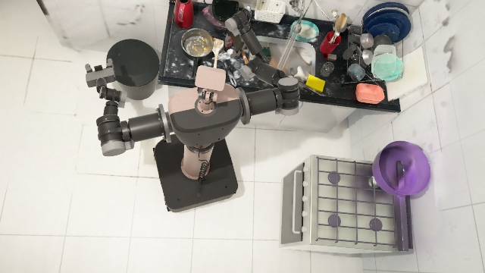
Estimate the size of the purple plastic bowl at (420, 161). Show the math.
Actual size ~ 30.7 cm
Edges: (372, 168), (430, 168)
Size in pixels = 430 - 372 = 58 px
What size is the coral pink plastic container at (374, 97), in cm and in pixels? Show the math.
Actual size ~ 17.9 cm
Edges: (355, 91), (384, 95)
Size in pixels = sqrt((384 - 355)**2 + (95 - 91)**2) = 29 px
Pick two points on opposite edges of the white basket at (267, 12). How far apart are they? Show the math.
Actual size ~ 18.2 cm
Edges: (255, 8), (284, 12)
Size in pixels = sqrt((284 - 255)**2 + (12 - 8)**2) = 29 px
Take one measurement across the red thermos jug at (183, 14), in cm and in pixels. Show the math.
Actual size ~ 11.0 cm
Edges: (174, 14), (193, 14)
Size in pixels = 193 - 174 = 19 px
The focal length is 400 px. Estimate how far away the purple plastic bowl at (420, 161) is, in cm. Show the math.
Depth = focal length * actual size / size in pixels = 400 * 30.7 / 58 = 211.7 cm
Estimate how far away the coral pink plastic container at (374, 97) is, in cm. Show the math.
Depth = focal length * actual size / size in pixels = 400 * 17.9 / 29 = 246.9 cm
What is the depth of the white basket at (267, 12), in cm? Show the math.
Depth = focal length * actual size / size in pixels = 400 * 18.2 / 29 = 251.0 cm
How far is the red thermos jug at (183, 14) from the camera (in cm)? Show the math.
Depth = focal length * actual size / size in pixels = 400 * 11.0 / 19 = 231.6 cm
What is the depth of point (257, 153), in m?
2.991
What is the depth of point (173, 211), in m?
2.631
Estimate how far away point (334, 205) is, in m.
2.183
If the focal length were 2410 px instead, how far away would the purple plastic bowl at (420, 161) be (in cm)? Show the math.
Depth = focal length * actual size / size in pixels = 2410 * 30.7 / 58 = 1275.6 cm
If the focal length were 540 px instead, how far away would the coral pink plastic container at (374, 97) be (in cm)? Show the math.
Depth = focal length * actual size / size in pixels = 540 * 17.9 / 29 = 333.3 cm
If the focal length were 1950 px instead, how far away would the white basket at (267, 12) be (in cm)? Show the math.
Depth = focal length * actual size / size in pixels = 1950 * 18.2 / 29 = 1223.8 cm
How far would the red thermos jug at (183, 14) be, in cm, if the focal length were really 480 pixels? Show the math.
Depth = focal length * actual size / size in pixels = 480 * 11.0 / 19 = 277.9 cm
